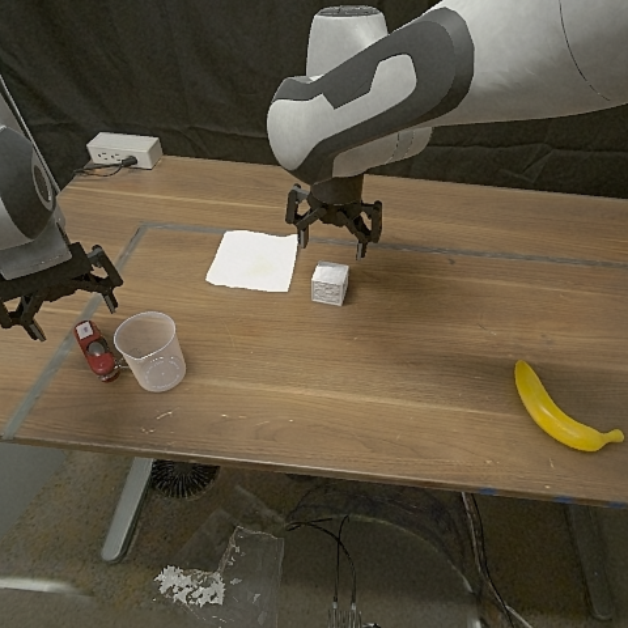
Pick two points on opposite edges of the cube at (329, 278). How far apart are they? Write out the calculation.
Actual size ≈ 7.1 cm
Endpoints: (325, 303), (333, 263)
Apparent size = sqrt((333 - 325)^2 + (303 - 263)^2) = 41 px
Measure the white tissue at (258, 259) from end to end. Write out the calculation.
Actual size ≈ 14.8 cm
Endpoints: (216, 255), (294, 264)
Apparent size = sqrt((294 - 216)^2 + (264 - 255)^2) = 79 px
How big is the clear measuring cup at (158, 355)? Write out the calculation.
Actual size ≈ 11.3 cm
Endpoints: (133, 316), (176, 384)
Apparent size = sqrt((176 - 133)^2 + (384 - 316)^2) = 80 px
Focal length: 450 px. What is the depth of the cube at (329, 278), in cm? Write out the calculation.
Depth = focal length * actual size / apparent size = 450 * 7.1 / 41 = 77.9 cm
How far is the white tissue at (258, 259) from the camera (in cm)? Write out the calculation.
Depth = focal length * actual size / apparent size = 450 * 14.8 / 79 = 84.3 cm
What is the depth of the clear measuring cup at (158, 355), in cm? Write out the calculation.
Depth = focal length * actual size / apparent size = 450 * 11.3 / 80 = 63.6 cm
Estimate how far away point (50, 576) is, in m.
1.227
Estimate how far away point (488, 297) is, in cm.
81.3
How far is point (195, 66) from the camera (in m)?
0.914
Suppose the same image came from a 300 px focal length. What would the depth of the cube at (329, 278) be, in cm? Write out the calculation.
Depth = focal length * actual size / apparent size = 300 * 7.1 / 41 = 52.0 cm
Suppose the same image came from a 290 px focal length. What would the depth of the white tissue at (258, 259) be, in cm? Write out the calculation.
Depth = focal length * actual size / apparent size = 290 * 14.8 / 79 = 54.3 cm
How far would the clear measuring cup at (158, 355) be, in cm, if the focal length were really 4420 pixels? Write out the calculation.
Depth = focal length * actual size / apparent size = 4420 * 11.3 / 80 = 624.3 cm
